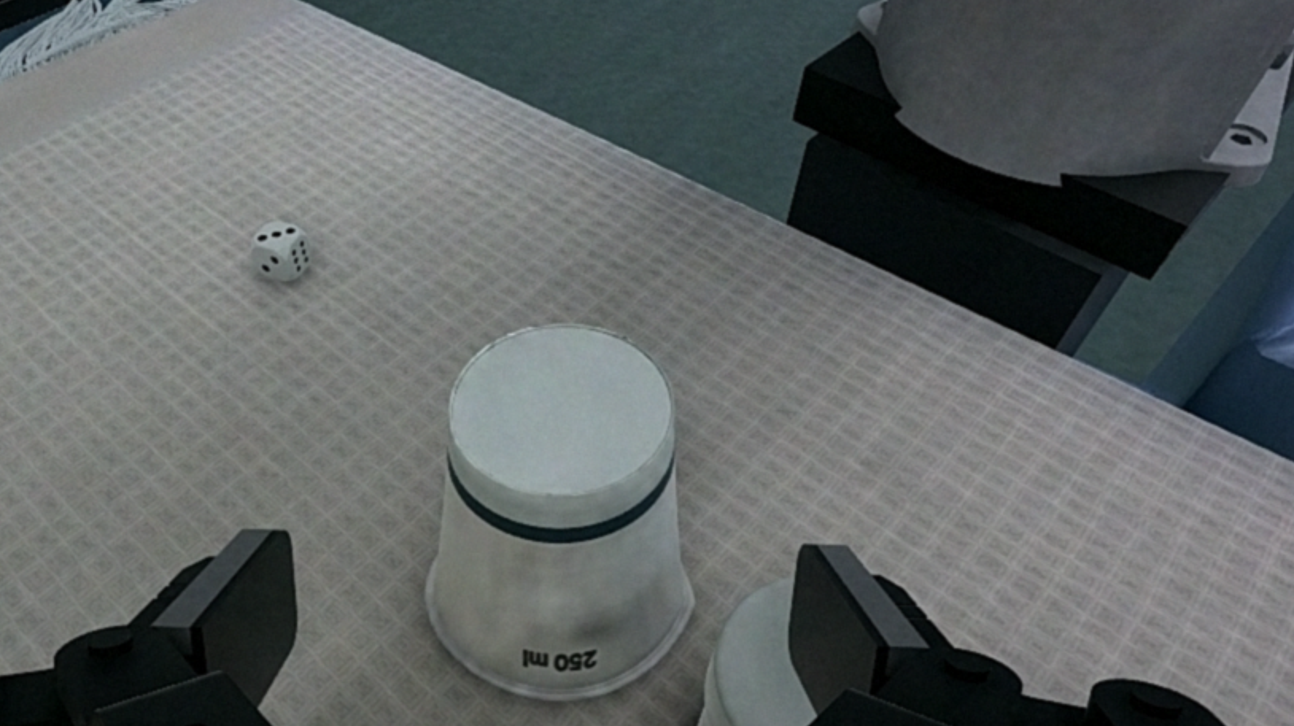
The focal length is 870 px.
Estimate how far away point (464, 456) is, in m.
0.184
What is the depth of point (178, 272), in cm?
34.8
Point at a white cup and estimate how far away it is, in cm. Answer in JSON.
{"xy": [550, 456], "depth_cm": 18.5}
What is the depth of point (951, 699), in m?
0.096
